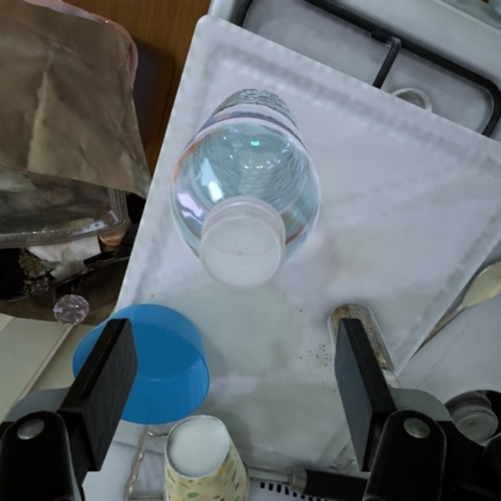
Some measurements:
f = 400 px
- How far must the end effector travel sideways and vertically to aim directly at the point at (354, 102)?
A) 0.078 m right, 0.054 m up
B) 0.078 m right, 0.054 m down
C) 0.078 m left, 0.054 m up
D) 0.078 m left, 0.054 m down
- A
- distance left right from fingers to the point at (455, 262)?
A) 0.179 m left
B) 0.179 m right
- B
- The point at (425, 197) right of the gripper?
A) Yes
B) No
- A
- what's the forward distance to the point at (354, 102) from the fingertips along the gripper's axis
A) 0.383 m
B) 0.197 m
C) 0.743 m
- B
- How much further along its pointing direction must the tool tip go to reach the level of the point at (455, 262)?
A) 0.301 m
B) 0.458 m
C) 0.198 m
D) 0.697 m
- C
